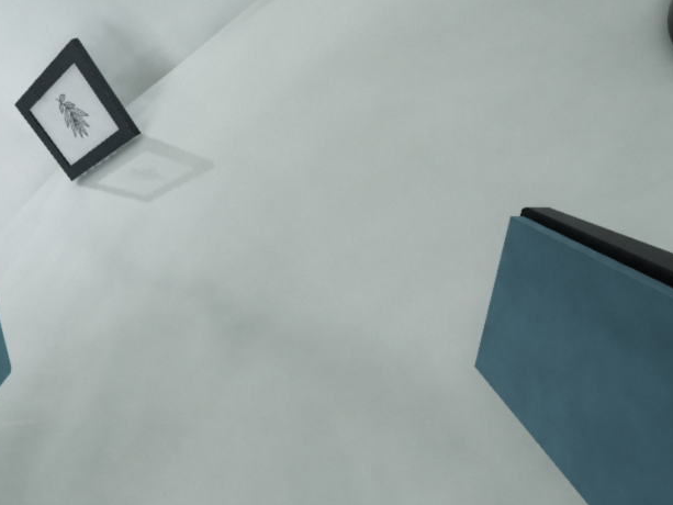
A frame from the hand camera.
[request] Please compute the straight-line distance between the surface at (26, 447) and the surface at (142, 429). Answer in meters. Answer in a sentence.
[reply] As the crow flies, the surface at (26, 447) to the surface at (142, 429) is 0.126 m.
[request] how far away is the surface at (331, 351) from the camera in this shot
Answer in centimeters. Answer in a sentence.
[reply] The distance between the lens and the surface at (331, 351) is 16.8 cm.
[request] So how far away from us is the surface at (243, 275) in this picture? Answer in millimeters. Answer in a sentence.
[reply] The surface at (243, 275) appears at a camera distance of 221 mm.
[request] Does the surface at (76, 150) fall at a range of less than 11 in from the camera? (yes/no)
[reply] no
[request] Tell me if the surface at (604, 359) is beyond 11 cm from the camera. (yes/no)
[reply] no
